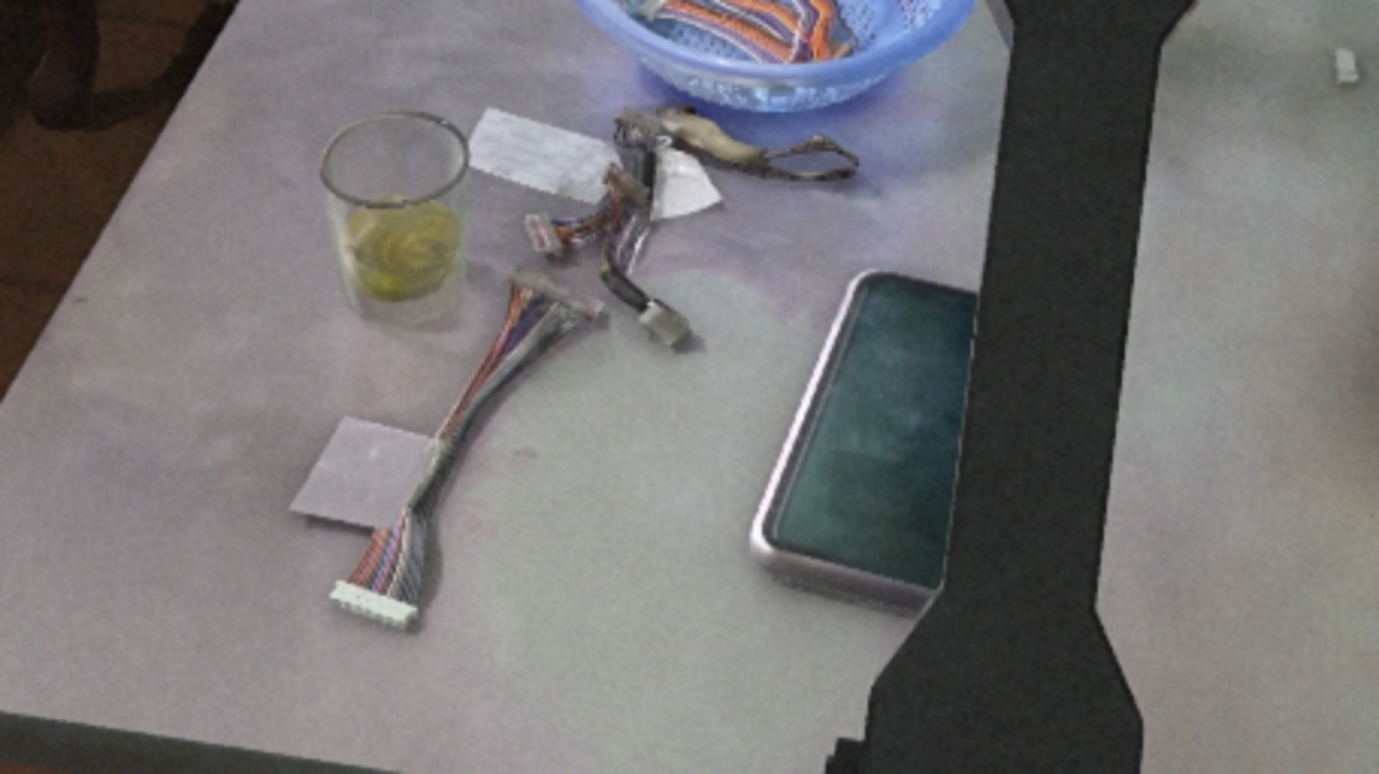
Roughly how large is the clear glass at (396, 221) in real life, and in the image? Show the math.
Real span ≈ 8.4 cm
Opposite edges: (396, 108), (396, 325)
Span in pixels = 325 - 108 = 217 px
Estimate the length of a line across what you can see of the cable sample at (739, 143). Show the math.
Real span ≈ 8.5 cm
Opposite edges: (662, 125), (855, 170)
Span in pixels = √((855 - 662)² + (170 - 125)²) = 198 px
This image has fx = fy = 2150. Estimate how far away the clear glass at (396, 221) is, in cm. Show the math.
Depth = focal length · real span / span in pixels = 2150 · 8.4 / 217 = 83.2 cm
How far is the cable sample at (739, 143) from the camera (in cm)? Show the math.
Depth = focal length · real span / span in pixels = 2150 · 8.5 / 198 = 92.3 cm
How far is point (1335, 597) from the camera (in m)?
0.772
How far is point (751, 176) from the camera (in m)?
0.922
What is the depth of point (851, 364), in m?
0.825
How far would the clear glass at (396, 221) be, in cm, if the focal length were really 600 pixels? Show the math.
Depth = focal length · real span / span in pixels = 600 · 8.4 / 217 = 23.2 cm
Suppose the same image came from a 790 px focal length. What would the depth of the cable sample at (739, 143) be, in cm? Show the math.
Depth = focal length · real span / span in pixels = 790 · 8.5 / 198 = 33.9 cm
